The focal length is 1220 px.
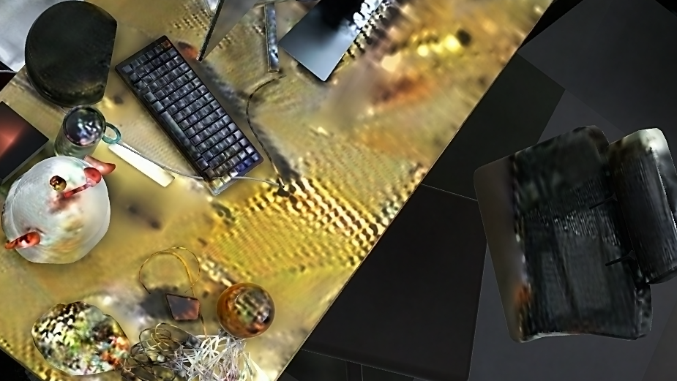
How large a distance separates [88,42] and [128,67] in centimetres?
9.7

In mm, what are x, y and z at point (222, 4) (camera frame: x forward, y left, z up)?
(2144, 204, 327)

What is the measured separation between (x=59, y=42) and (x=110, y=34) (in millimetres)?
104

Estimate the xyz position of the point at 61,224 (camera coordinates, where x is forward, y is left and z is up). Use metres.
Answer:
(2.149, 0.487, -0.059)

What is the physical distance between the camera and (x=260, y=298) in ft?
7.616

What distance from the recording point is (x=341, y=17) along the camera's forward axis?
8.653 ft

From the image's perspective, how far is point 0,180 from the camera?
2257 millimetres

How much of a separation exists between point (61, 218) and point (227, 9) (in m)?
0.477

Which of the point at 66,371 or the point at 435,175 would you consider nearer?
the point at 66,371

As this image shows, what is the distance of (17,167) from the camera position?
2.263m

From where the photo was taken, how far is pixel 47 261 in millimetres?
2234

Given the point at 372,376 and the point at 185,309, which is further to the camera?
the point at 372,376

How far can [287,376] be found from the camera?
3.173 metres

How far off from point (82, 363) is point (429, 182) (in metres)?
1.455

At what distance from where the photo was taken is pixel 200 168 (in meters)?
2.417

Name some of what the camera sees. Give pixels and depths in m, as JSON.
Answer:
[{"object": "dark rectangular panel", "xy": [350, 11], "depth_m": 2.649}, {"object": "black box", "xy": [23, 142], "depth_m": 2.272}, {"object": "keyboard", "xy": [208, 151], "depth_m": 2.424}, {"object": "dark tumbler", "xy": [85, 122], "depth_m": 2.257}, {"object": "round black case", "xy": [77, 34], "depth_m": 2.359}, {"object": "white chicken hat", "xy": [69, 227], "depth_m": 2.159}]

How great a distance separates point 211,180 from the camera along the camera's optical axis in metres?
2.421
